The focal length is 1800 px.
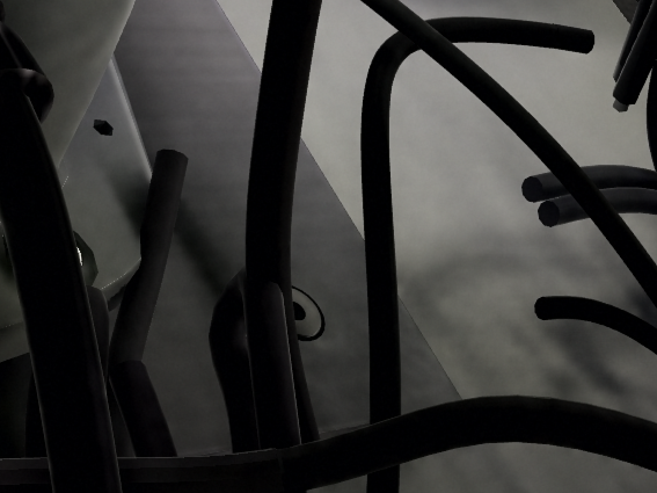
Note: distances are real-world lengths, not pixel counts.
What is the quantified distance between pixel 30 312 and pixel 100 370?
0.01 metres

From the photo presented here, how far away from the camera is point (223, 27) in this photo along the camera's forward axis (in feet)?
1.32

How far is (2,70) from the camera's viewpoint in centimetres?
22.9

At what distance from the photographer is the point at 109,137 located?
1.064ft

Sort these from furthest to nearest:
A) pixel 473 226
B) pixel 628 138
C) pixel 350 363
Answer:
pixel 628 138
pixel 473 226
pixel 350 363

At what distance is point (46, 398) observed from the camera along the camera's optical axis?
0.22 meters

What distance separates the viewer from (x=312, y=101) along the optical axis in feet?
1.40

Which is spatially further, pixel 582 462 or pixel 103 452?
pixel 582 462

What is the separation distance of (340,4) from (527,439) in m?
0.23

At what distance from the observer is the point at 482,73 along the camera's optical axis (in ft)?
1.17

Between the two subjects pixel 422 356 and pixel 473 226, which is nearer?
pixel 422 356

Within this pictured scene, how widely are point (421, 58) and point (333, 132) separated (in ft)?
0.17

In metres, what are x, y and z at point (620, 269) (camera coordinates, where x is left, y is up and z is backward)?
(-0.072, -0.006, -0.446)

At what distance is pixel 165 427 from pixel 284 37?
0.06m

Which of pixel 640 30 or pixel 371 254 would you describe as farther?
pixel 640 30

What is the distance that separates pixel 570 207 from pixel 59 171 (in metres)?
0.13

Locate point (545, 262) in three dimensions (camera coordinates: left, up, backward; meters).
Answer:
(-0.052, -0.004, -0.432)

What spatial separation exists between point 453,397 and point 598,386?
64 millimetres

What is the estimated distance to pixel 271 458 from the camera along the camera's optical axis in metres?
0.25

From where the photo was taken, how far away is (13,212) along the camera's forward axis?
0.733 feet

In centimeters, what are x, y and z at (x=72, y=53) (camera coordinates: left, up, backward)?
(4.0, 3.0, -27.9)

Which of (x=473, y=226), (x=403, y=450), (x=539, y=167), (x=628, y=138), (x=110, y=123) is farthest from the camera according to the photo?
(x=628, y=138)

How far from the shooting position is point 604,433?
0.24 m
